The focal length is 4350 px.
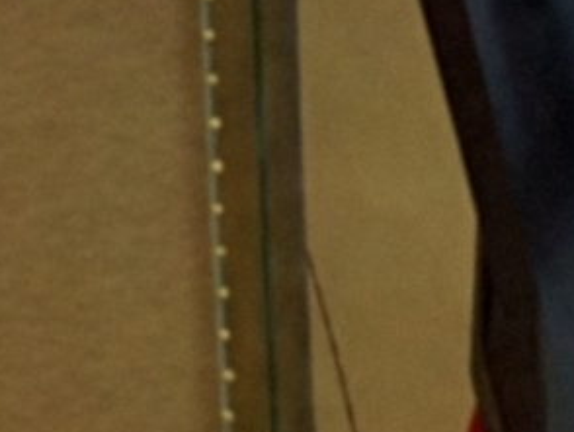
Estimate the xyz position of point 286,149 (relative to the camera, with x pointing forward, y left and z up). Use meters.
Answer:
(0.380, 0.000, 0.006)

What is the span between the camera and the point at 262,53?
0.371 meters

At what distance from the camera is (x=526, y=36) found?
39.7cm

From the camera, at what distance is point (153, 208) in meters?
0.371

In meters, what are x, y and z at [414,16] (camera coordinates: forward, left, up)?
(0.721, -0.021, 0.033)

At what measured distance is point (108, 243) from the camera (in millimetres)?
372

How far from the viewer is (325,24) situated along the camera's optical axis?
2.377 ft

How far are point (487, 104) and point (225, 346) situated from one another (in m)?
0.036

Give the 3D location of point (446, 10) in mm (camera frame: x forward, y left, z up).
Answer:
(399, -15, 19)

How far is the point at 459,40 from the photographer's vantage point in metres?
0.398

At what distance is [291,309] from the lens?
1.276 feet

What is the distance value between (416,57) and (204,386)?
334 mm

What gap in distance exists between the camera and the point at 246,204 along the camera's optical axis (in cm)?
37.6

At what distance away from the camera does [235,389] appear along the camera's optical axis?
384 millimetres

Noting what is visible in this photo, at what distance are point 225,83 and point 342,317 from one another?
277 mm
